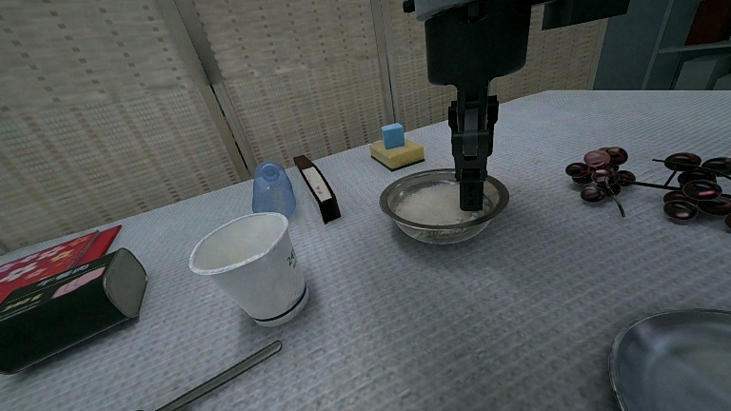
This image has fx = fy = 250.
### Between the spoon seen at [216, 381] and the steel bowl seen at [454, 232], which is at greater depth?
I'd go with the steel bowl.

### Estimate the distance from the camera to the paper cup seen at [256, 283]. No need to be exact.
0.19 m from the camera.

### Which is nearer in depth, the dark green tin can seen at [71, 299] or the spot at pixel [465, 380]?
I'd say the spot at pixel [465, 380].

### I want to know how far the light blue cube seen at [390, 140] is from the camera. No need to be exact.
Approximately 0.47 m.

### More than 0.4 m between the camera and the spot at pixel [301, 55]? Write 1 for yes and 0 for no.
1

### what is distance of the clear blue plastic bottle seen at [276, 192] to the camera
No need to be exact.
About 0.35 m.

